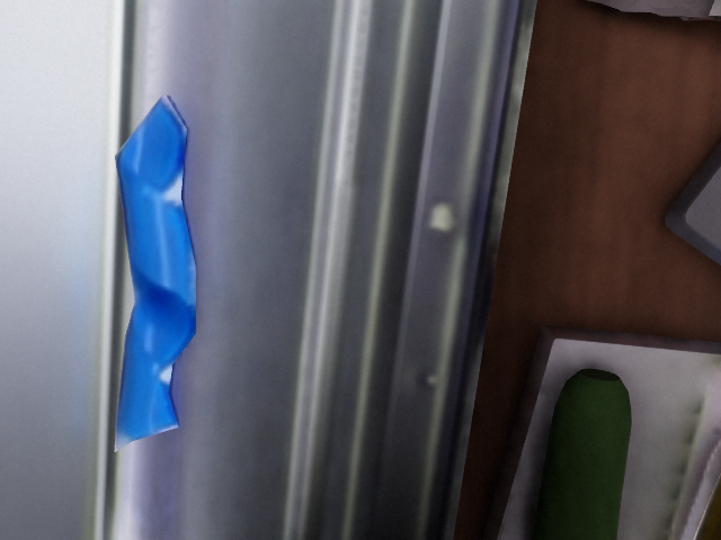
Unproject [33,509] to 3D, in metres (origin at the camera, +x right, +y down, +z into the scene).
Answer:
(-0.058, 0.042, 0.156)

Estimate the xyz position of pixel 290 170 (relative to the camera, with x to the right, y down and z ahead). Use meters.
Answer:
(-0.010, -0.014, 0.121)

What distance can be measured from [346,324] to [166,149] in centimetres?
4.0

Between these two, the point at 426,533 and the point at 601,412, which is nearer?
the point at 426,533

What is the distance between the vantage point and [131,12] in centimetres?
13.3

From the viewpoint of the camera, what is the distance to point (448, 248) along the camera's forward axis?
111 millimetres

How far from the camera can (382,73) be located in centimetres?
11.1

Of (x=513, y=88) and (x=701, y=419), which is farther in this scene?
(x=701, y=419)

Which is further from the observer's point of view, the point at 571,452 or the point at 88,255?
the point at 571,452

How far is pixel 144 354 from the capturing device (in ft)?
0.466

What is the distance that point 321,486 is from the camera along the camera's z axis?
0.416 feet

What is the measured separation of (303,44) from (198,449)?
6.7 cm

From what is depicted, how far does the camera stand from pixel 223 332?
0.443ft

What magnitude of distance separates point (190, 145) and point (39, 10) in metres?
0.031

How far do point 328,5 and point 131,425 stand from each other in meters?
0.076

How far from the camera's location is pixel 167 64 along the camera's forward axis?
0.133m

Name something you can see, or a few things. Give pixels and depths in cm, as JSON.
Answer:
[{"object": "blue tape scrap", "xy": [151, 261], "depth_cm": 13.7}, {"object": "yellow green pliers", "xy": [577, 459], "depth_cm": 19.3}]

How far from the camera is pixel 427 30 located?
0.346ft
